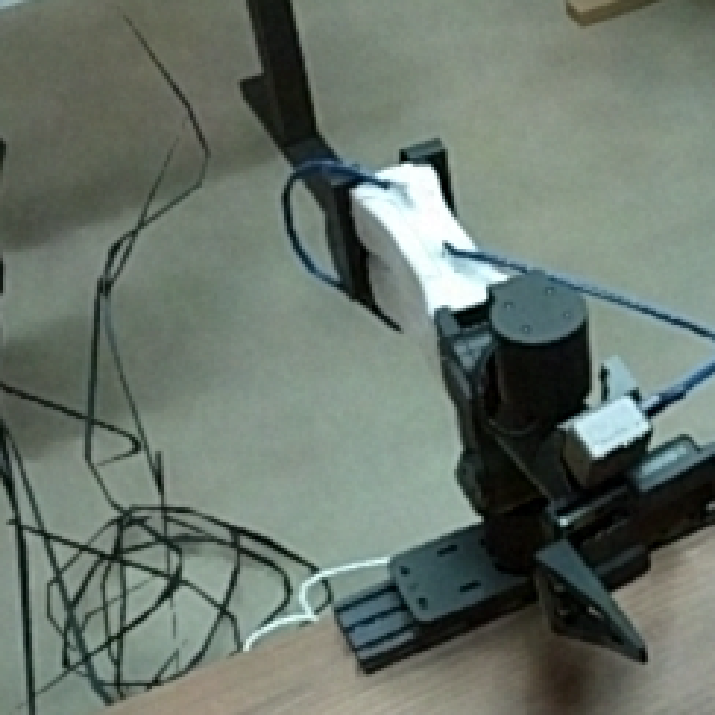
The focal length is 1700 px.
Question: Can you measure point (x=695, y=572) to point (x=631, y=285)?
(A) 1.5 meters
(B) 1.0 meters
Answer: A

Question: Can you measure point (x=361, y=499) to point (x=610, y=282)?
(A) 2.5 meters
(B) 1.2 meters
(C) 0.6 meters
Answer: C

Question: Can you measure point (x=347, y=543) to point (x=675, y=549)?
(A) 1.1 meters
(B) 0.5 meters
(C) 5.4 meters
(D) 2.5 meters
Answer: A

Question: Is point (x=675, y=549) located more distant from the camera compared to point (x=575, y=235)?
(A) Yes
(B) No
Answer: B

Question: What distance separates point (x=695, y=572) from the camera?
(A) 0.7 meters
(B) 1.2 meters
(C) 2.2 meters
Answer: B

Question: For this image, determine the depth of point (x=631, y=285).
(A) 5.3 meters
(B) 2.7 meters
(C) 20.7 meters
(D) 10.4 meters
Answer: B

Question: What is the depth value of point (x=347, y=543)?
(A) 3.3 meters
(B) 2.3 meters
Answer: B

